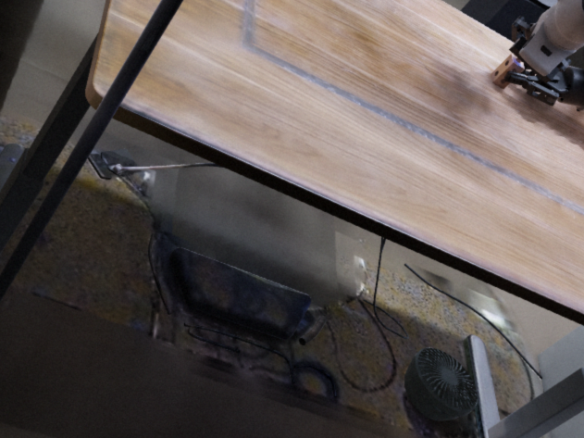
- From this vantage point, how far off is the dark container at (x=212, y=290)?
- around 7.6 ft
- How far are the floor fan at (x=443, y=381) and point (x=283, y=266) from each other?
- around 1.7 ft
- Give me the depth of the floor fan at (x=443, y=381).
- around 8.3 ft
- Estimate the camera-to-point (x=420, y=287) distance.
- around 9.4 ft
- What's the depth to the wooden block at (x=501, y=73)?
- around 6.2 ft
